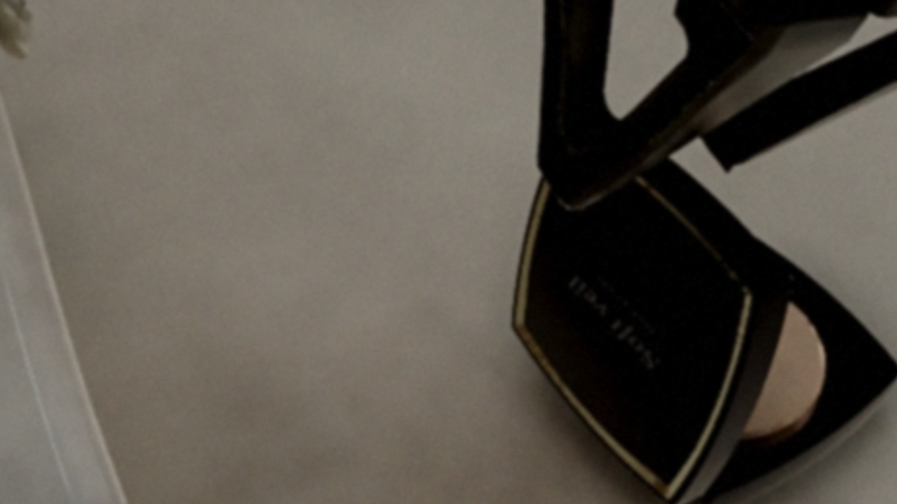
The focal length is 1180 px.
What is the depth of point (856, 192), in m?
0.342
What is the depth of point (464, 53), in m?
0.393
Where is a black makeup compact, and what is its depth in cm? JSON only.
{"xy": [727, 335], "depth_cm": 22.3}
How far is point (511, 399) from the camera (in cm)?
29.3
